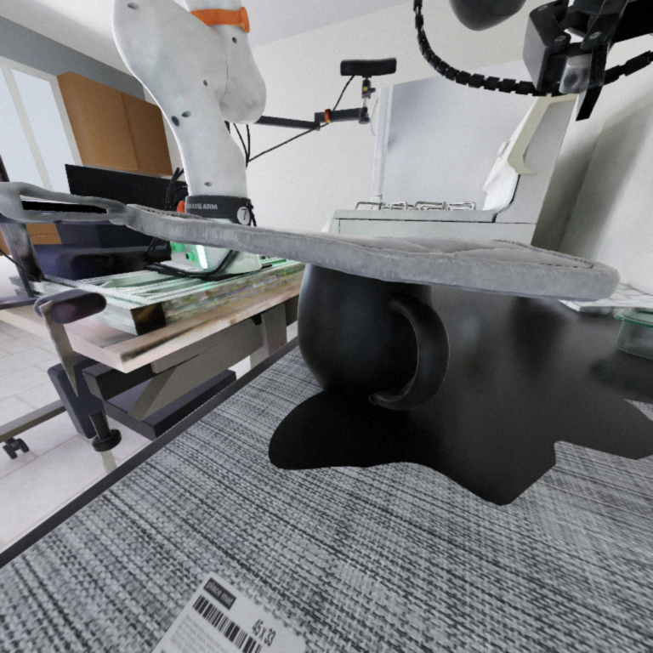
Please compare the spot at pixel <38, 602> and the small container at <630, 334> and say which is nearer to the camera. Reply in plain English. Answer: Closer: the spot at pixel <38, 602>
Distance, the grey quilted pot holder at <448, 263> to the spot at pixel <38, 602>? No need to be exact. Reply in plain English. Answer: Just about 19 centimetres.
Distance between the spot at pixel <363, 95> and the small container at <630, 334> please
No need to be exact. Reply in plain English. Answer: My estimate is 88 centimetres.
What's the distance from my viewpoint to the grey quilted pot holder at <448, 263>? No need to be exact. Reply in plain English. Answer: I'd estimate 8 centimetres.
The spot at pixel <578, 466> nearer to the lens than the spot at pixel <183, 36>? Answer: yes
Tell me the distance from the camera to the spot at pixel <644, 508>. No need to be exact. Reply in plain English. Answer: 13 centimetres from the camera.
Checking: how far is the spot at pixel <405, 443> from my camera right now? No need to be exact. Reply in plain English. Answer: Around 17 centimetres.
